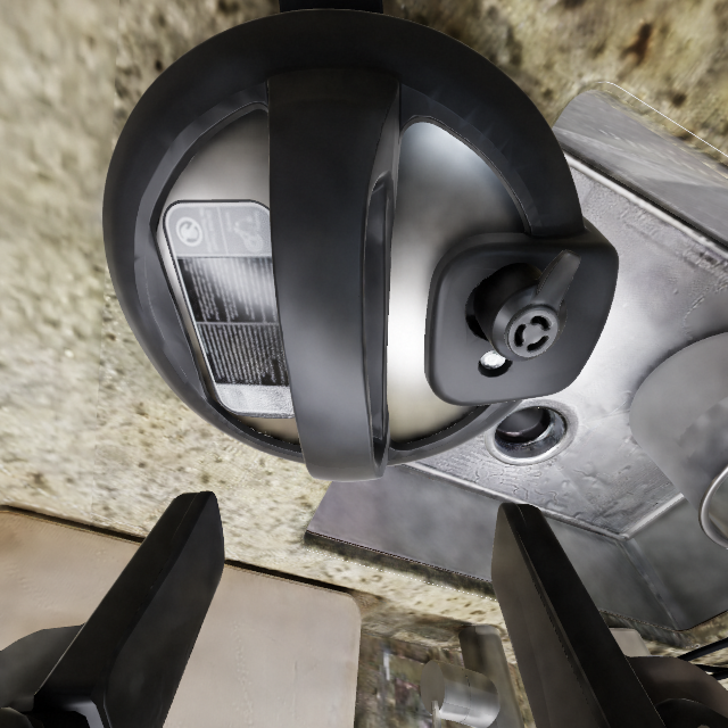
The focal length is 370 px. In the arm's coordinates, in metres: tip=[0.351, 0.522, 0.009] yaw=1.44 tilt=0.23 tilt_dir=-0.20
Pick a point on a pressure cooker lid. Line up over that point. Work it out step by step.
Pressure cooker lid: at (275, 159)
Going straight down, the gripper lands at: (357, 389)
Gap right in the image ≈ -0.024 m
Gap up in the image ≈ 0.066 m
Image right, in the arm's axes = (cos(yaw), sin(yaw)) = (cos(1.44), sin(1.44)) = (0.130, 0.991)
Image up, in the arm's axes = (-sin(yaw), cos(yaw)) = (-0.991, 0.130)
Move = gap right × image right + gap up × image up = -0.024 × (0.130, 0.991) + 0.066 × (-0.991, 0.130) = (-0.069, -0.015) m
Goal = tip + move = (0.351, 0.522) + (-0.069, -0.015) = (0.282, 0.507) m
Length of the move = √((-0.069)² + (-0.015)²) = 0.071 m
Lined up already (within 0.02 m)? 0.071 ≥ 0.02, so no
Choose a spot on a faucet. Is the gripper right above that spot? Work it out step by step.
Faucet: at (464, 695)
Going straight down, the gripper lands at: (357, 389)
Gap right in the image ≈ 0.098 m
Gap up in the image ≈ -0.389 m
Image right, in the arm's axes = (cos(yaw), sin(yaw)) = (cos(1.44), sin(1.44)) = (0.130, 0.991)
Image up, in the arm's axes = (-sin(yaw), cos(yaw)) = (-0.991, 0.130)
Move = gap right × image right + gap up × image up = 0.098 × (0.130, 0.991) + (-0.389) × (-0.991, 0.130) = (0.398, 0.047) m
Goal = tip + move = (0.351, 0.522) + (0.398, 0.047) = (0.749, 0.569) m
Length of the move = √(0.398² + 0.047²) = 0.401 m
Lined up (within 0.02 m)? 0.401 ≥ 0.02, so no
